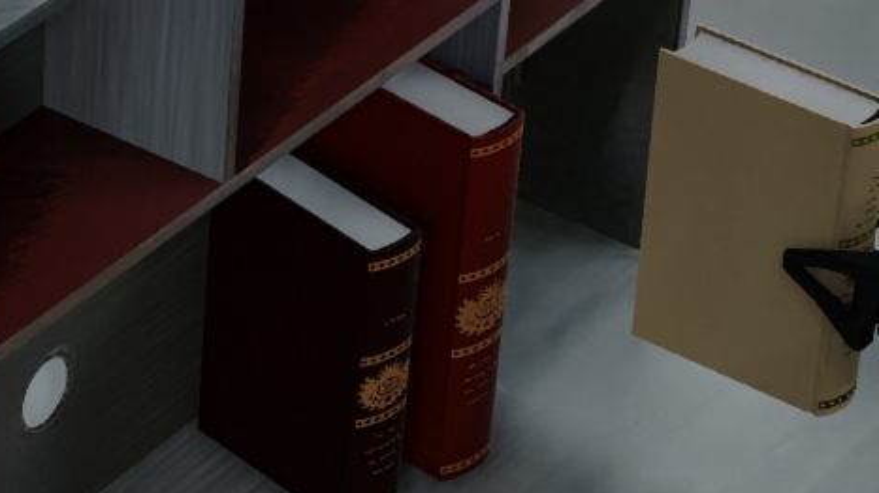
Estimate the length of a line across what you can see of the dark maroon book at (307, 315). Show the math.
Physical span: about 23.1 cm
Edge pixels: (291, 492), (321, 165)
Span in the image = sqrt((321 - 291)^2 + (492 - 165)^2) = 328 px
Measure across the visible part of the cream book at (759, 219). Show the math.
Physical span: about 22.9 cm
Edge pixels: (744, 383), (776, 54)
Span in the image = sqrt((776 - 744)^2 + (383 - 54)^2) = 331 px
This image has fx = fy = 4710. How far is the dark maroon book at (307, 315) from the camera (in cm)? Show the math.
Distance from the camera = focal length * physical span / span in the image = 4710 * 23.1 / 328 = 331.7 cm
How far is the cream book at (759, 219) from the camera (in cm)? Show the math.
Distance from the camera = focal length * physical span / span in the image = 4710 * 22.9 / 331 = 325.9 cm
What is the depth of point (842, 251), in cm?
305.0
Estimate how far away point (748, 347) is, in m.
3.140
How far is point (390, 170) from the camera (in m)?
3.115
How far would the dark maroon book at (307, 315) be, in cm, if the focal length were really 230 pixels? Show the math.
Distance from the camera = focal length * physical span / span in the image = 230 * 23.1 / 328 = 16.2 cm
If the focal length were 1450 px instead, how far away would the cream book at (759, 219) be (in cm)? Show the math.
Distance from the camera = focal length * physical span / span in the image = 1450 * 22.9 / 331 = 100.3 cm
